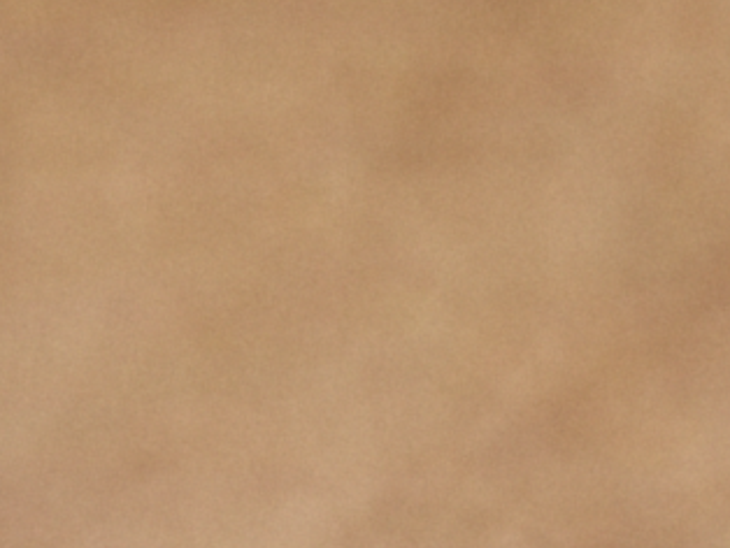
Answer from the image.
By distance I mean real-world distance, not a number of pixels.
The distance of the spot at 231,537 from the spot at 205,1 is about 3 cm.
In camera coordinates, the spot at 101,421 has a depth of 6 cm.
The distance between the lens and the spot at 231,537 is 7 cm.
